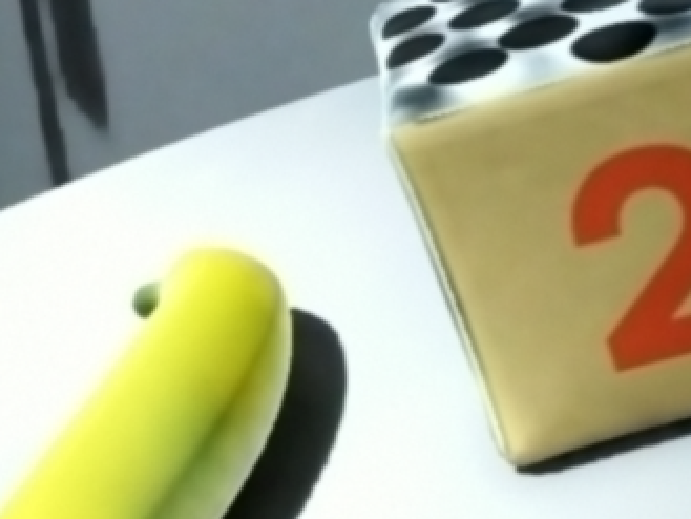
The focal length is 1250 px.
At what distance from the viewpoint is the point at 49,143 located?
1328 millimetres

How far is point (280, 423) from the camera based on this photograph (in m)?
0.300

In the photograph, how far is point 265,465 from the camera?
0.286 metres

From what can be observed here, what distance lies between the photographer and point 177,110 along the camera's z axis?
3.801ft

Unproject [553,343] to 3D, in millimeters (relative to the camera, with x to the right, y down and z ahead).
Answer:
(39, 16, 237)

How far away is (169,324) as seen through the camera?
27.3cm

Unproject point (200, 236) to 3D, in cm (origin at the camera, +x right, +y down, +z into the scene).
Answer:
(-4.9, -0.8, 41.8)

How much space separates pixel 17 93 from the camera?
4.309 feet

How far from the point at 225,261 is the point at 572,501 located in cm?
10.9

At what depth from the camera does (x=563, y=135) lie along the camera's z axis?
218mm

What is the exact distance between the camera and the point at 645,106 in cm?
21.6

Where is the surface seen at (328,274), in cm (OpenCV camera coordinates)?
(-0.5, 0.4, 36.2)

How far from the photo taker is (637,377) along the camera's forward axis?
24.1 centimetres
